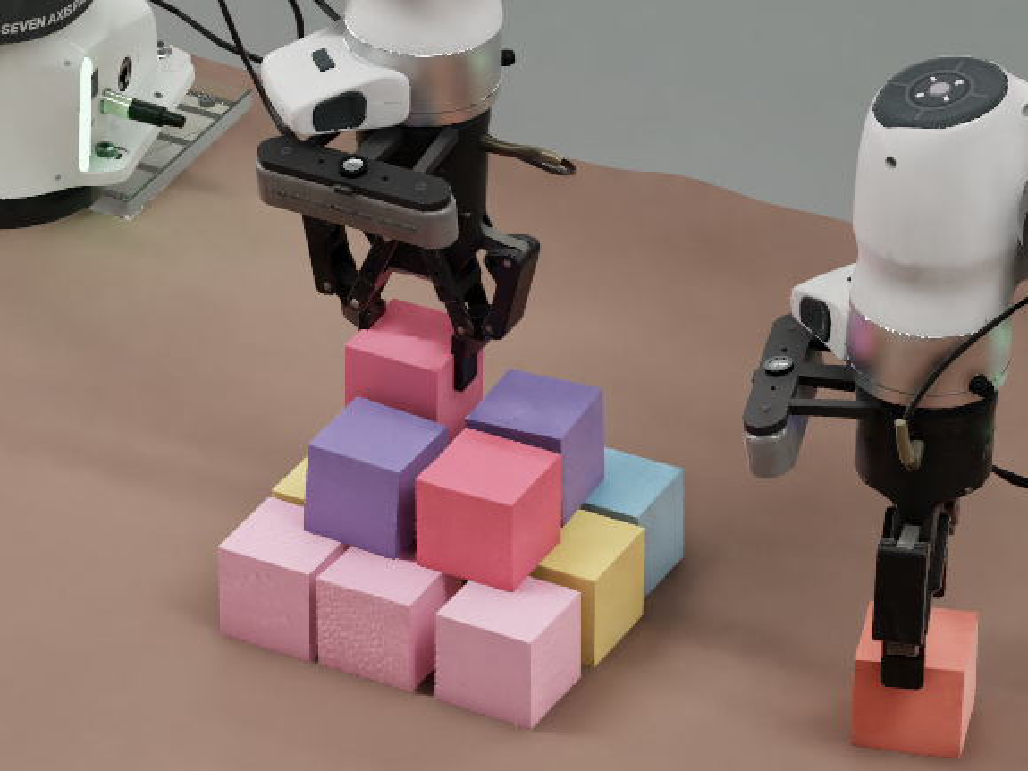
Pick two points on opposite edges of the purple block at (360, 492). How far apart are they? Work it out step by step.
Actual size: about 8.2 cm
Endpoints: (344, 543), (389, 408)
Size in the image = sqrt((389 - 344)^2 + (543 - 408)^2) = 142 px
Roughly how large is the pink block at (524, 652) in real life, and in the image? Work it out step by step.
Actual size: about 8.6 cm
Endpoints: (436, 650), (580, 654)
Size in the image = sqrt((580 - 436)^2 + (654 - 650)^2) = 144 px
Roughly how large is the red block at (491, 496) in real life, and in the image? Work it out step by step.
Actual size: about 8.3 cm
Endpoints: (468, 579), (508, 440)
Size in the image = sqrt((508 - 468)^2 + (579 - 440)^2) = 145 px
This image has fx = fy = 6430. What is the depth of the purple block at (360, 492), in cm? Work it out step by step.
Distance = focal length * actual size / size in the image = 6430 * 8.2 / 142 = 371.3 cm
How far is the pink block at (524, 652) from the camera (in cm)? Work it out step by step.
Distance = focal length * actual size / size in the image = 6430 * 8.6 / 144 = 384.0 cm
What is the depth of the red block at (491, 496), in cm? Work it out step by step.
Distance = focal length * actual size / size in the image = 6430 * 8.3 / 145 = 368.1 cm
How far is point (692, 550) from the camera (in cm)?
377.2
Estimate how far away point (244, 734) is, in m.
3.629
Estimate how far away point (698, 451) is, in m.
3.861
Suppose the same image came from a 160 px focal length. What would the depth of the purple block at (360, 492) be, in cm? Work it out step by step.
Distance = focal length * actual size / size in the image = 160 * 8.2 / 142 = 9.2 cm
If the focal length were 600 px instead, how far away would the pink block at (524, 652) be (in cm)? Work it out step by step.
Distance = focal length * actual size / size in the image = 600 * 8.6 / 144 = 35.8 cm
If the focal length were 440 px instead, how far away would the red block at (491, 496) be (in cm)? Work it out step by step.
Distance = focal length * actual size / size in the image = 440 * 8.3 / 145 = 25.2 cm
